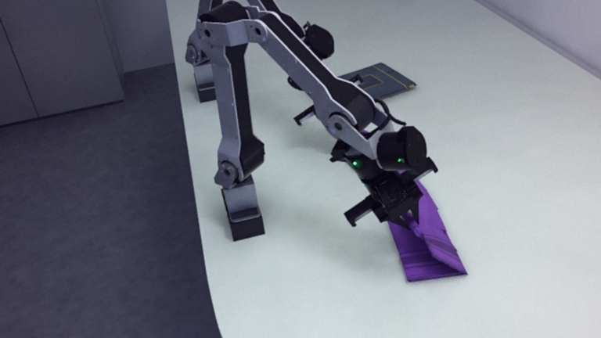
1. Would the spot at pixel (473, 199) be farther from the viewpoint than the spot at pixel (401, 284)?
yes
2. Would the spot at pixel (162, 329) be farther from the viewpoint than the spot at pixel (236, 120)?
yes
3. Would the spot at pixel (186, 298) be farther from the viewpoint than the spot at pixel (518, 222)?
yes
4. the depth at the spot at pixel (352, 174)?
1.31 m
5. Straight-line distance, the spot at pixel (186, 298) to the spot at pixel (518, 222)?
1.30 m
